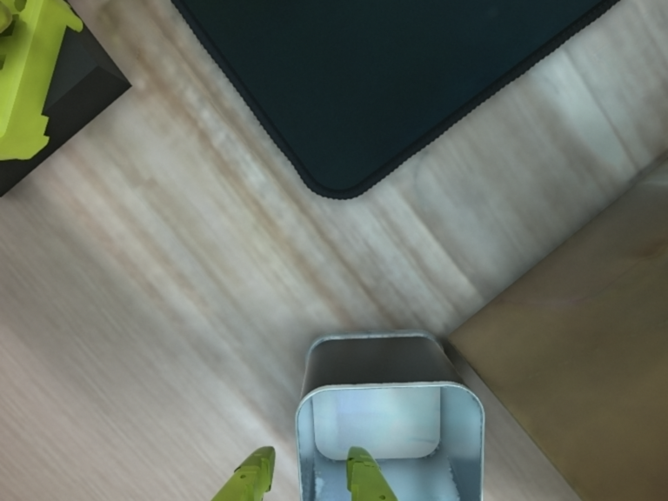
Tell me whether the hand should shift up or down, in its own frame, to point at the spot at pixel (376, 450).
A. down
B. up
A. down

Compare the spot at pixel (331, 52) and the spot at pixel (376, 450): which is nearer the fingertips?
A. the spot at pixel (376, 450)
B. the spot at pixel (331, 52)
A. the spot at pixel (376, 450)

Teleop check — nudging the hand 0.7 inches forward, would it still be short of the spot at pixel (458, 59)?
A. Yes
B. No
A. Yes

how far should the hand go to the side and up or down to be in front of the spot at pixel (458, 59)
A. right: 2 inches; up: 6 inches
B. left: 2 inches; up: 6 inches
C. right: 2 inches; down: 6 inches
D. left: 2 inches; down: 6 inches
A. right: 2 inches; up: 6 inches

